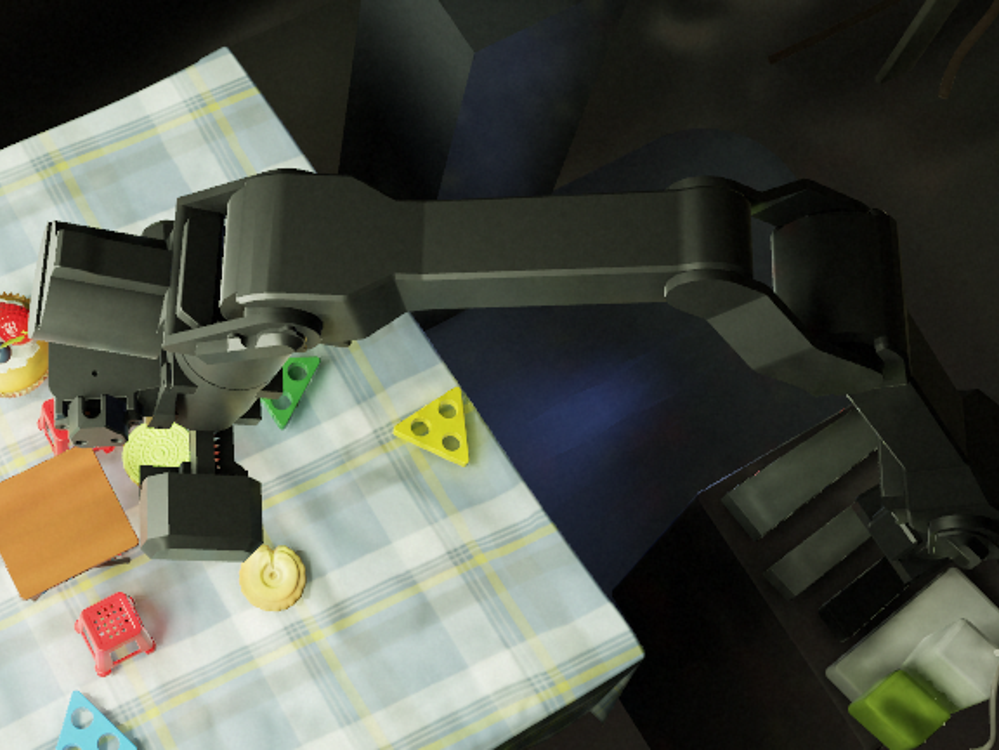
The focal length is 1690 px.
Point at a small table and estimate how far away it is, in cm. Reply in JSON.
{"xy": [89, 530], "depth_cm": 97.1}
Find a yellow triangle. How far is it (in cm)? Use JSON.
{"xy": [444, 427], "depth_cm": 107.8}
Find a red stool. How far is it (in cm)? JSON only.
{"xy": [103, 651], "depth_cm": 97.9}
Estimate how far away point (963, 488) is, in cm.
93.6
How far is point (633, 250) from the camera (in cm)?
71.7
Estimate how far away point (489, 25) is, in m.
1.200
